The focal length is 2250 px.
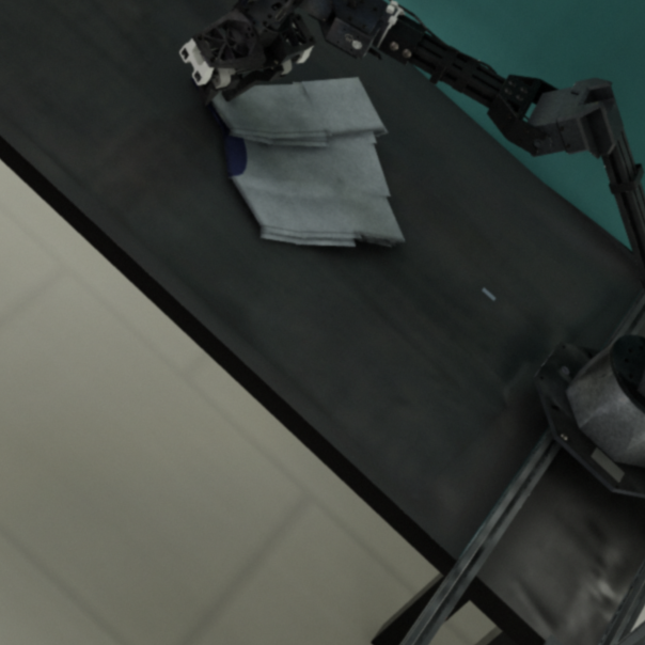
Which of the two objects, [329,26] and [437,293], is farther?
[437,293]

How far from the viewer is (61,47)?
243.7cm

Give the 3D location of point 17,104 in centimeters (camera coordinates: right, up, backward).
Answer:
(-31.6, 22.6, -233.0)

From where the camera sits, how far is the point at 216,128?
98.84 inches

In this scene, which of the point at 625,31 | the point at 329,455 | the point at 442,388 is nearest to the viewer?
the point at 329,455

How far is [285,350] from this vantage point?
7.655ft

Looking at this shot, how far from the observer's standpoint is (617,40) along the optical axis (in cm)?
276.2

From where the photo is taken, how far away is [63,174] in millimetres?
2302

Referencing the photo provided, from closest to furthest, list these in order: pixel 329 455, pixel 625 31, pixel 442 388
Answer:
pixel 329 455 < pixel 442 388 < pixel 625 31

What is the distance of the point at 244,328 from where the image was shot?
2316 millimetres

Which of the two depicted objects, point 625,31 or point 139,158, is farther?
point 625,31

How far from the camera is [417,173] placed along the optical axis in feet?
8.842

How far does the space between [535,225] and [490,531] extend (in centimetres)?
57.4

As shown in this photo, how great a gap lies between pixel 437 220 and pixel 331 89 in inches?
7.85

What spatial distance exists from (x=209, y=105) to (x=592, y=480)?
599mm

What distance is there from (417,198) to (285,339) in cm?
38.6

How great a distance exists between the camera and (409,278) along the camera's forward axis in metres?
2.548

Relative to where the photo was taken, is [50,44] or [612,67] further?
[612,67]

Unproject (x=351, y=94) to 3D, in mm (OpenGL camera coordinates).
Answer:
(34, 267, -2632)

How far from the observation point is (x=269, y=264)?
2411 mm

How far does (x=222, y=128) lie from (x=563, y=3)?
20.23 inches

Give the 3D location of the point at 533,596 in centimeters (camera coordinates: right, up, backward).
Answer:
(21.7, -28.2, -231.9)

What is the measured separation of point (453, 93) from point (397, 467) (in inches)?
27.21
